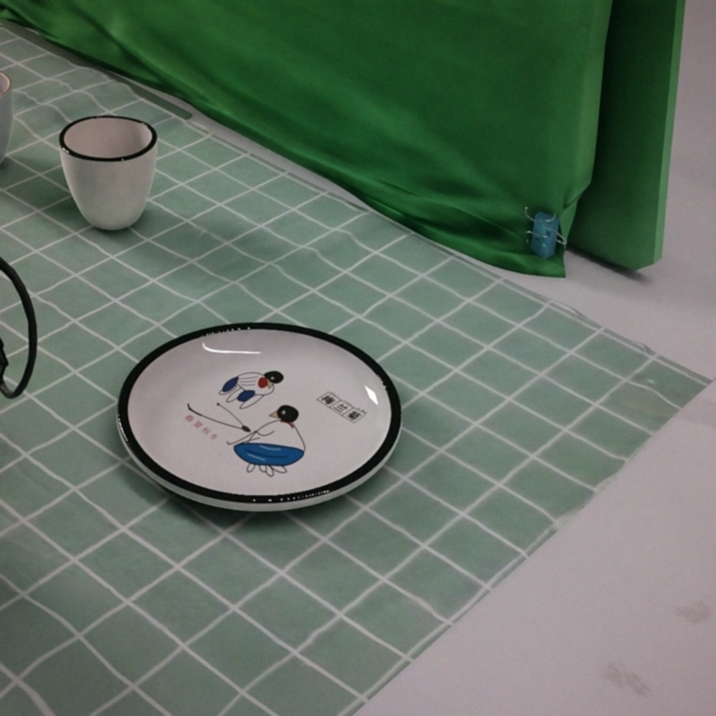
From this vantage point, how far off is the white plate near [205, 393] in cm? 91.5 centimeters or so.
The white cup near [107, 165] vs the spot at pixel [68, 57]: is the first one farther from the camera? no
How much distance separates the camera from the spot at pixel [439, 249] in cm? The camera is 109.3 centimeters from the spot at pixel [439, 249].
I want to know how far the spot at pixel [559, 484] is from the camera. (Unit: cm) Approximately 87.3 centimeters.
Can you tell how far the spot at pixel [200, 94] is from the camera in cm? Around 123.4 centimeters.
How far is the spot at pixel [135, 78] from me, looking through this camera in cm? Maybe 130.4 centimeters.
What's the camera depth reading for the spot at pixel [448, 470] in cm? It's roughly 87.8 centimeters from the lens.
